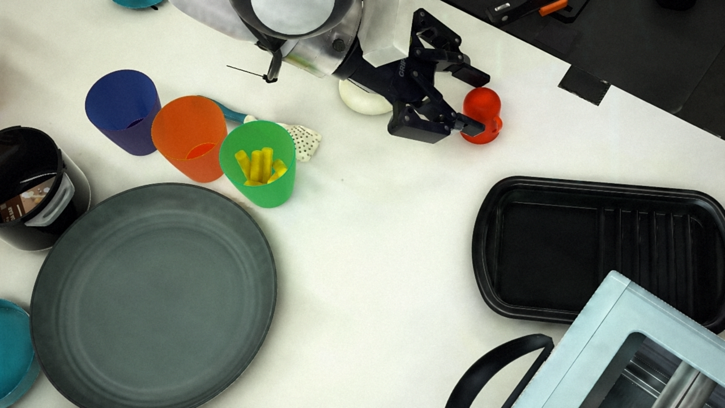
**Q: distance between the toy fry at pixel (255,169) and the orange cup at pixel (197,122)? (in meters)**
Close to 0.092 m.

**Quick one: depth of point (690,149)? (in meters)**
That's 0.878 m.

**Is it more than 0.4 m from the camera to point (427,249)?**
yes

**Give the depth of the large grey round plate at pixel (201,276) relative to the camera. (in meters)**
Looks like 0.849 m.

